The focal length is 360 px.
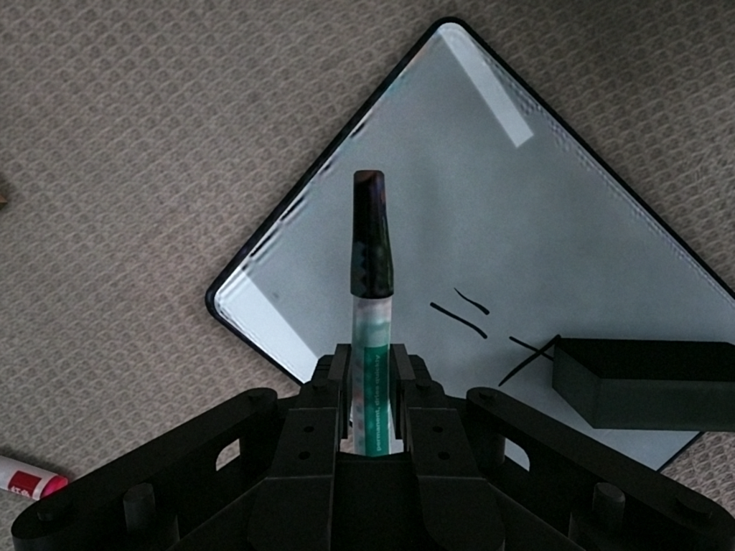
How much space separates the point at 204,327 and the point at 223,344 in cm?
1.6

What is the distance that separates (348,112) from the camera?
0.209 meters

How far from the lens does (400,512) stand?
0.066m

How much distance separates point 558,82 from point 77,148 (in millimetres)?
284

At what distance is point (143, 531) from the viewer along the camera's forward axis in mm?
69

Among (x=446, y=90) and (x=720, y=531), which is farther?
(x=446, y=90)

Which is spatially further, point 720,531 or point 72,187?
point 72,187

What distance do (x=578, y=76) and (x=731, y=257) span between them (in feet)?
0.485

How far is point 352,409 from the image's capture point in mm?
152

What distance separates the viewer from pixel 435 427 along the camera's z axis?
3.25 inches

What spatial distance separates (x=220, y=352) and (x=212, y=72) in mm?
169

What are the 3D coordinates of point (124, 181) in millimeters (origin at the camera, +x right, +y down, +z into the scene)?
(-146, -56, 215)

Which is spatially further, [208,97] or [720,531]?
[208,97]

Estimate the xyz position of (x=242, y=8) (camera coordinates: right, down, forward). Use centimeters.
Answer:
(-7.0, -14.9, 20.0)

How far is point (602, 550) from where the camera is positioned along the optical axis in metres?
0.066

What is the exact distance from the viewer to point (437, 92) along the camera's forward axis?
202 mm

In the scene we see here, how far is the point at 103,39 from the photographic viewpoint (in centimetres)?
20.3
